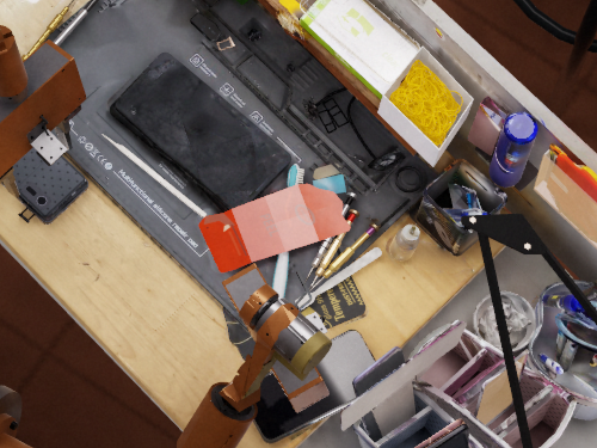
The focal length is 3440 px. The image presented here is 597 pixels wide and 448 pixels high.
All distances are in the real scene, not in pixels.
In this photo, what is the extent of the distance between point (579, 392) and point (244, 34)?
599mm

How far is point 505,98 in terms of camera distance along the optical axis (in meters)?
3.984

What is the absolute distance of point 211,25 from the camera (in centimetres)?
419.3

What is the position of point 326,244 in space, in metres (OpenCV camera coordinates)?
(0.034, 0.024, 4.104)

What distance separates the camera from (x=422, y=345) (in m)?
4.093

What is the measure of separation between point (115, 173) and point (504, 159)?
47.5 centimetres

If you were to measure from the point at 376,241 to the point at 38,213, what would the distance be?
1.333 feet

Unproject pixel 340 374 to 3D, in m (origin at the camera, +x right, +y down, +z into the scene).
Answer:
(0.050, 0.178, 4.055)

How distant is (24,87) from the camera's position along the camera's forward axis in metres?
3.897

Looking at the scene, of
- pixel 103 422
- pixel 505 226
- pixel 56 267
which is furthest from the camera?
pixel 103 422

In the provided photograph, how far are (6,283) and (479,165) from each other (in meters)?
0.901

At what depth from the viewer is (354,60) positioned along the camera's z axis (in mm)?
4035

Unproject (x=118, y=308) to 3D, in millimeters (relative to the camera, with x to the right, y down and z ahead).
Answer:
(-213, 100, 4069)

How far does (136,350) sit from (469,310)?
16.63 inches

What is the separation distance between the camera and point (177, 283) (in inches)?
160.89

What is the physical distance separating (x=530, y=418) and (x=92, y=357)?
3.267 ft

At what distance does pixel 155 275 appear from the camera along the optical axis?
4.088 meters

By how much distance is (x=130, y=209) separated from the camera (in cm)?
410.7

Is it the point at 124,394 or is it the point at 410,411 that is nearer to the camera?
the point at 410,411

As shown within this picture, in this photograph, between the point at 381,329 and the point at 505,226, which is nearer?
the point at 505,226

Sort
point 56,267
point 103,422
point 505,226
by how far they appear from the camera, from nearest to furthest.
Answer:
point 505,226 < point 56,267 < point 103,422

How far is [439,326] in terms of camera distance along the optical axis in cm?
417.3

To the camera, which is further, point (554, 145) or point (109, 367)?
point (109, 367)
